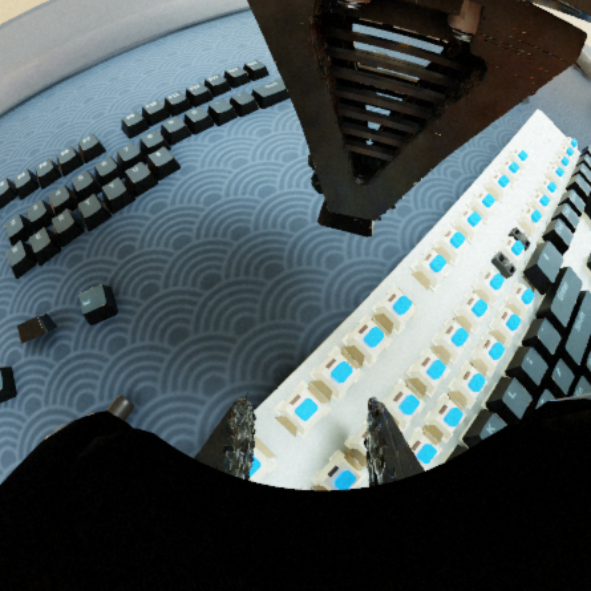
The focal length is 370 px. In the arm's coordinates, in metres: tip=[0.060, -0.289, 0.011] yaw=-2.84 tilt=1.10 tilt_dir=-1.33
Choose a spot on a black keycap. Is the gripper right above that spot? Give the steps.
Black keycap: pixel (0, 387)
Going straight down, the gripper lands at: (306, 414)
Gap right in the image: about -0.156 m
Gap up in the image: about -0.002 m
Image right, in the arm's axes = (cos(yaw), sin(yaw)) = (cos(-2.84), sin(-2.84)) = (-0.955, -0.297)
Image up, in the arm's axes = (-sin(yaw), cos(yaw)) = (0.297, -0.955)
Move = gap right * image right + gap up * image up = -0.156 * (-0.955, -0.297) + (-0.002) * (0.297, -0.955) = (0.148, 0.048) m
Target = tip + move = (0.060, -0.289) + (0.148, 0.048) = (0.208, -0.241) m
Length of the move = sqrt(0.148^2 + 0.048^2) = 0.156 m
Lined up (within 0.02 m)? 0.156 >= 0.02, so no
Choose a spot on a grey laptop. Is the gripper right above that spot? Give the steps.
Grey laptop: pixel (116, 19)
Going straight down, the gripper lands at: (306, 414)
Gap right in the image: about -0.224 m
Gap up in the image: about 0.384 m
Image right, in the arm's axes = (cos(yaw), sin(yaw)) = (cos(-2.84), sin(-2.84)) = (-0.955, -0.297)
Image up, in the arm's axes = (-sin(yaw), cos(yaw)) = (0.297, -0.955)
Move = gap right * image right + gap up * image up = -0.224 * (-0.955, -0.297) + 0.384 * (0.297, -0.955) = (0.328, -0.300) m
Target = tip + move = (0.060, -0.289) + (0.328, -0.300) = (0.388, -0.589) m
Length of the move = sqrt(0.328^2 + (-0.300)^2) = 0.445 m
Lined up (within 0.02 m)? 0.445 >= 0.02, so no
